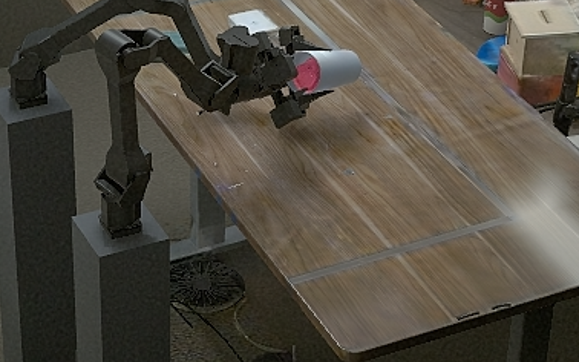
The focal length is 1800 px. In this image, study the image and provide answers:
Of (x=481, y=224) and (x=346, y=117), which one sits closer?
(x=481, y=224)

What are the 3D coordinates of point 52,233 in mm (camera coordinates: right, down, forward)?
(-506, 113, 3875)

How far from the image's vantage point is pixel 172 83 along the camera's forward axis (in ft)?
12.544

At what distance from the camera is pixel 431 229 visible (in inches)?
134.15

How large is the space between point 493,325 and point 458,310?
1.391m

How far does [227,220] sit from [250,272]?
0.243 m

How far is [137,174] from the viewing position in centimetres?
329.6

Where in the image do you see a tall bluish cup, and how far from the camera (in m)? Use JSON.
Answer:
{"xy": [340, 69], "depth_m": 3.600}

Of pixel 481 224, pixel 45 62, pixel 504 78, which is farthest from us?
pixel 504 78

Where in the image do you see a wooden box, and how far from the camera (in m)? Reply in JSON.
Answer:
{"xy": [547, 28], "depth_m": 3.875}

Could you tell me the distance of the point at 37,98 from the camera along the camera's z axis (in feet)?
12.216

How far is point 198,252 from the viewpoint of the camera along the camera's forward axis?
15.557 ft

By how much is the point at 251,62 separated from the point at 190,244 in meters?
1.459

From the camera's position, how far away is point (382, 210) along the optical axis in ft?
11.330

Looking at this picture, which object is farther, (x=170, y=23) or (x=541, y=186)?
(x=170, y=23)

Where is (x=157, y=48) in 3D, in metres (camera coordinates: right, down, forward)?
(-0.235, -0.235, 3.199)

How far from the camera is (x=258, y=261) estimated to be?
4769 mm

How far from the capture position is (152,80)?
12.570 feet

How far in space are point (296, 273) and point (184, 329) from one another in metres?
1.292
